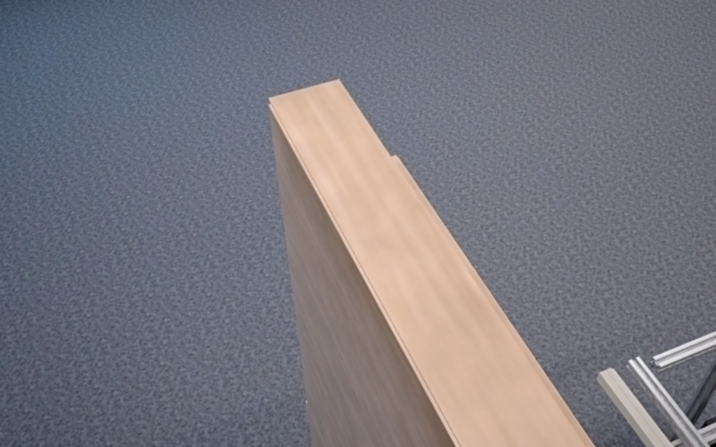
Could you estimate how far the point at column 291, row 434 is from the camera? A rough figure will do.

Approx. 1.8 m

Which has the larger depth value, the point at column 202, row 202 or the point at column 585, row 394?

The point at column 202, row 202

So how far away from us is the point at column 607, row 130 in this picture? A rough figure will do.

Approx. 2.4 m

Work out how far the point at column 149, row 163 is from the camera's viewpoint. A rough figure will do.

Approx. 2.4 m

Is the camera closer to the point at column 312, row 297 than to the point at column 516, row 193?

Yes

